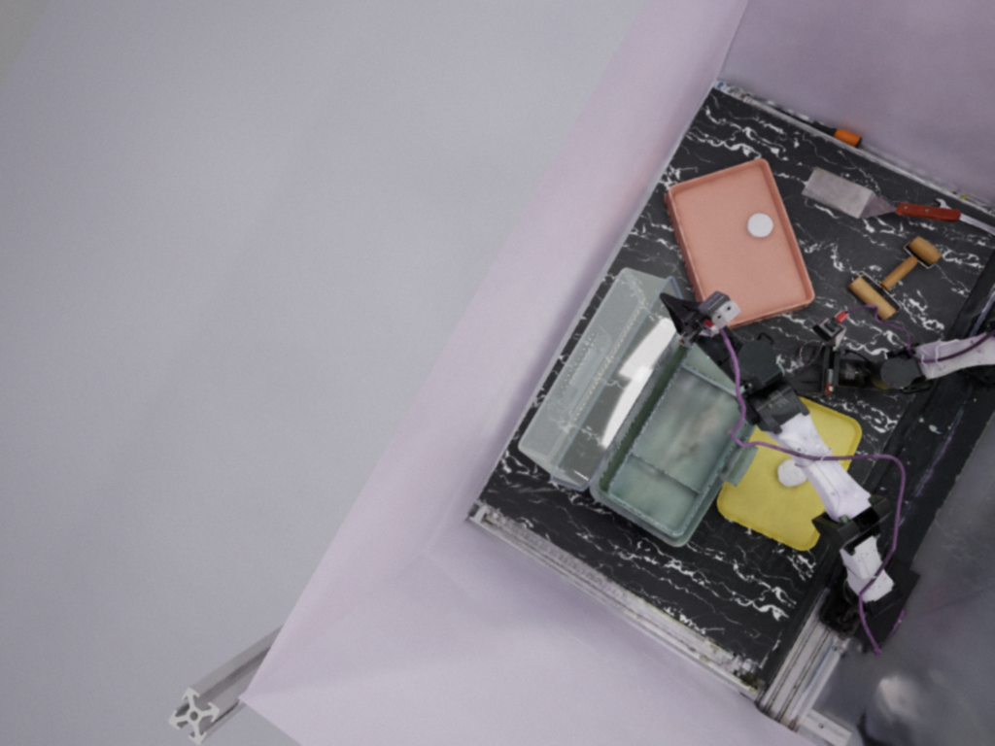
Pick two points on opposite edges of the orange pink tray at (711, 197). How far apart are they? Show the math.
Actual size ≈ 35.2 cm
Edges: (714, 173), (763, 319)
Apparent size = √((763 - 714)² + (319 - 173)²) = 154 px
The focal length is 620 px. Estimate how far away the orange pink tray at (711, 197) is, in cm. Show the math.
Depth = focal length × actual size / apparent size = 620 × 35.2 / 154 = 141.7 cm
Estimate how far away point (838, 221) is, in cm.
139.3
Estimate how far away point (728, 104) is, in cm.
144.7
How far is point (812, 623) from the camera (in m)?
1.333
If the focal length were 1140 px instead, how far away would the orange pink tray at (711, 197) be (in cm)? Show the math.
Depth = focal length × actual size / apparent size = 1140 × 35.2 / 154 = 260.6 cm
